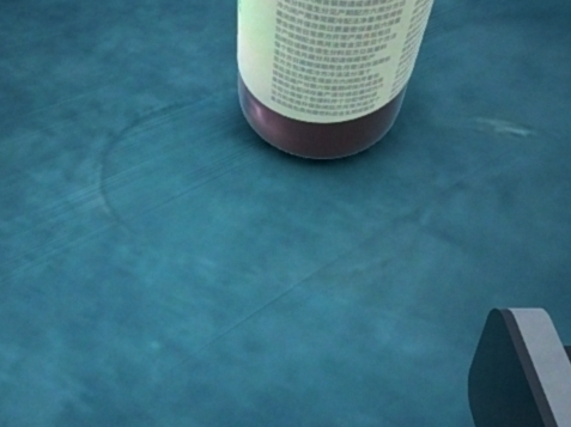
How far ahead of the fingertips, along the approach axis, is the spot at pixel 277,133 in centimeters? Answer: 15.2
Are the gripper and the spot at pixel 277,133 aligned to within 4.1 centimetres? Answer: no
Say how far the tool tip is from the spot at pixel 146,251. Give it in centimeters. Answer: 14.6
